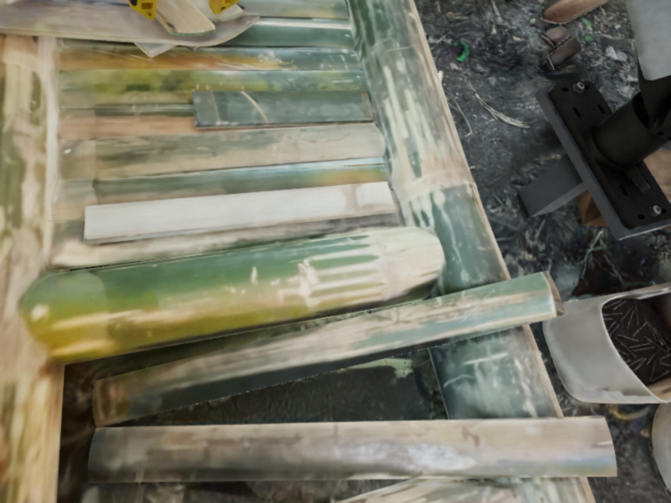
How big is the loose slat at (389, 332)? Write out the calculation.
Real size ≈ 48.4 cm
Opposite edges: (92, 404), (558, 292)
Apparent size = sqrt((558 - 92)^2 + (404 - 292)^2) = 479 px
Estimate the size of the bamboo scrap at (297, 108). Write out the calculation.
Real size ≈ 21.5 cm
Opposite edges: (194, 109), (371, 108)
Apparent size = sqrt((371 - 194)^2 + (109 - 108)^2) = 177 px
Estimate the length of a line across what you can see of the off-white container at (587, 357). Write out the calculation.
Real size ≈ 12.4 cm
Opposite edges: (606, 295), (606, 403)
Apparent size = 403 - 295 = 108 px
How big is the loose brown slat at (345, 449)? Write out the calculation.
Real size ≈ 49.0 cm
Opposite edges: (89, 453), (613, 446)
Apparent size = sqrt((613 - 89)^2 + (453 - 446)^2) = 524 px
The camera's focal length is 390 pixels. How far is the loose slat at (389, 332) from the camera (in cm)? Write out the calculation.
Distance from the camera = focal length * real size / apparent size = 390 * 48.4 / 479 = 39.4 cm
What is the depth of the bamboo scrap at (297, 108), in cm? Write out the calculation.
Distance from the camera = focal length * real size / apparent size = 390 * 21.5 / 177 = 47.4 cm
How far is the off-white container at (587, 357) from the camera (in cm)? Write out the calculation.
Distance from the camera = focal length * real size / apparent size = 390 * 12.4 / 108 = 44.8 cm
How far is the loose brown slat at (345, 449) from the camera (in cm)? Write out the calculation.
Distance from the camera = focal length * real size / apparent size = 390 * 49.0 / 524 = 36.5 cm
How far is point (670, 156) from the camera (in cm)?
60.1
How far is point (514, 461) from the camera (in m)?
0.35
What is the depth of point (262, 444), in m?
0.37
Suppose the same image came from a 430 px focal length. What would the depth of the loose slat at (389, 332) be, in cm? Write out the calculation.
Distance from the camera = focal length * real size / apparent size = 430 * 48.4 / 479 = 43.4 cm
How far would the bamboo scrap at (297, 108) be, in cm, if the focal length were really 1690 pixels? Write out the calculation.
Distance from the camera = focal length * real size / apparent size = 1690 * 21.5 / 177 = 205.3 cm
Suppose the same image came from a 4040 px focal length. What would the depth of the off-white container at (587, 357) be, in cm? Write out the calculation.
Distance from the camera = focal length * real size / apparent size = 4040 * 12.4 / 108 = 463.9 cm
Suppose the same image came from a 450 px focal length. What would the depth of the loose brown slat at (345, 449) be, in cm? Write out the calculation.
Distance from the camera = focal length * real size / apparent size = 450 * 49.0 / 524 = 42.1 cm
